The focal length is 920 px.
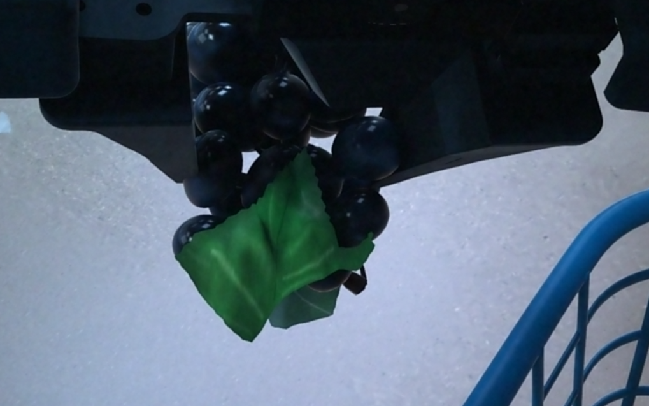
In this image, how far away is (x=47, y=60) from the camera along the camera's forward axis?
0.532ft

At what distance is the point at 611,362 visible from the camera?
0.45 metres

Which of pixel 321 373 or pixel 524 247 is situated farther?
pixel 524 247

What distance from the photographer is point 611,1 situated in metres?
0.20

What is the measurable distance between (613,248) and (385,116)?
283mm

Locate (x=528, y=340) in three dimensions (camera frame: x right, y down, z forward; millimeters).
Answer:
(54, 36, 243)

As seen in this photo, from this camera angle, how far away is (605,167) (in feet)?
1.76

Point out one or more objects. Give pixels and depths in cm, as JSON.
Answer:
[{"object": "blue plastic basket", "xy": [577, 270], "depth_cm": 26.1}]

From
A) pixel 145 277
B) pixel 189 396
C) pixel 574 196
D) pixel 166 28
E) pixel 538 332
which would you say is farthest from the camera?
pixel 574 196

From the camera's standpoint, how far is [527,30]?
0.20m

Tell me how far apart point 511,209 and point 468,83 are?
0.31 meters

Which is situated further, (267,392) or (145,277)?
(145,277)

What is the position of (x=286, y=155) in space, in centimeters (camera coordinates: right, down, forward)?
(-1.0, -1.2, 23.5)

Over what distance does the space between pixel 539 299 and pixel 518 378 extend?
1.05 inches

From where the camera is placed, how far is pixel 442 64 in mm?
175

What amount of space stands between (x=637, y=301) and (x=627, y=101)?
0.990ft

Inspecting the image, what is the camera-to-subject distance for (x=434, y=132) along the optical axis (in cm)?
22.6

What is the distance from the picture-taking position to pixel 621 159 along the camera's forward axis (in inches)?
21.36
